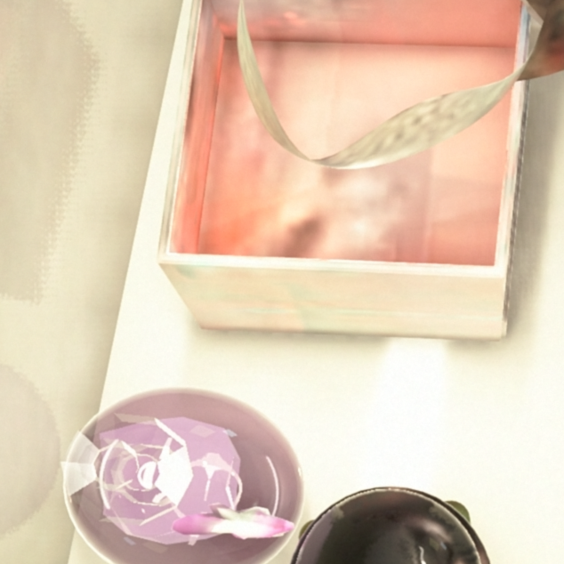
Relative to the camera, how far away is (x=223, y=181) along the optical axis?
0.425 metres

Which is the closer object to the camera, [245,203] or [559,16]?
[559,16]

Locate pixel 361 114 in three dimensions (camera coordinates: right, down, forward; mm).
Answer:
(21, -43, 425)

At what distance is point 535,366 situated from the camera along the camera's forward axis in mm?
437

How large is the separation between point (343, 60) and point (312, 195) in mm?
37

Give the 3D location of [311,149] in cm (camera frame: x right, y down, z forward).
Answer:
(0.8, -3.4, 42.5)

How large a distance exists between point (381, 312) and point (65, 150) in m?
0.092

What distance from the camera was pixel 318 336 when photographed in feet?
1.464

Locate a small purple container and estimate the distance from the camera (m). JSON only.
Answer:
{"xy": [191, 521], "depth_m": 0.396}

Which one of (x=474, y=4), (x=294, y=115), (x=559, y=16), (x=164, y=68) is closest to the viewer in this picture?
(x=559, y=16)

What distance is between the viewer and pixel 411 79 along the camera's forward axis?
0.426 metres

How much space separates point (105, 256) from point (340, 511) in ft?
0.348

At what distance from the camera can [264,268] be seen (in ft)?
1.266

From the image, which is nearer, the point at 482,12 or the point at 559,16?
the point at 559,16

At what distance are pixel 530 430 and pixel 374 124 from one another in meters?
0.091

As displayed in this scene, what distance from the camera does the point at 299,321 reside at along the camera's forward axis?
43.4 cm

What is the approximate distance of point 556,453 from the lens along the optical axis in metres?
0.431

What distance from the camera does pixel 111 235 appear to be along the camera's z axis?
0.435 m
